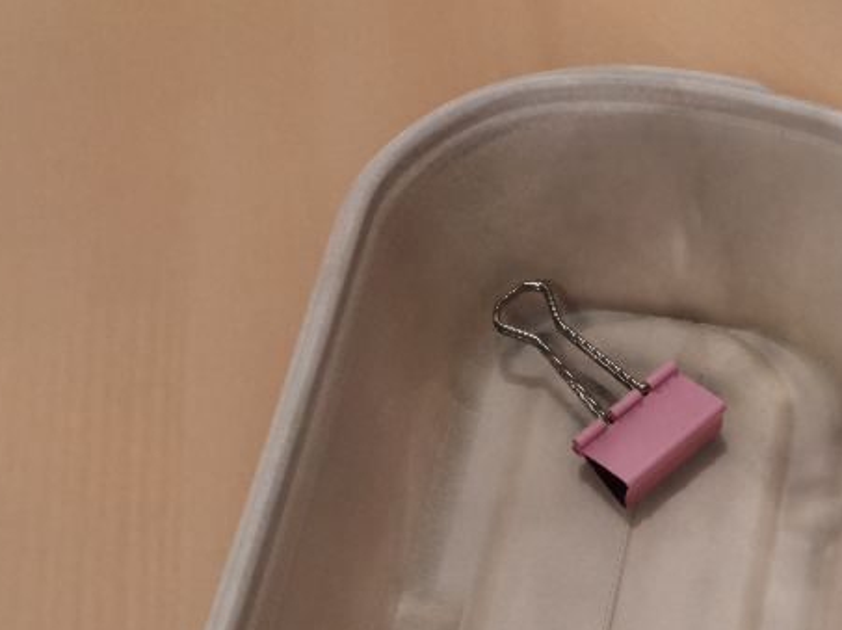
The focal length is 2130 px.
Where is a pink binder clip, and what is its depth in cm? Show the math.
Pixel: (636, 428)
Endpoints: (522, 282), (680, 462)
Size in pixels = sqrt((680 - 522)**2 + (462 - 282)**2) = 240 px
Physical size ~ 4.8 cm
Distance = focal length * physical size / size in pixels = 2130 * 4.8 / 240 = 42.6 cm
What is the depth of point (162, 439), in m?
0.418
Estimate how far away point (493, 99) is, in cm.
39.0
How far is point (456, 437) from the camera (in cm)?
41.3
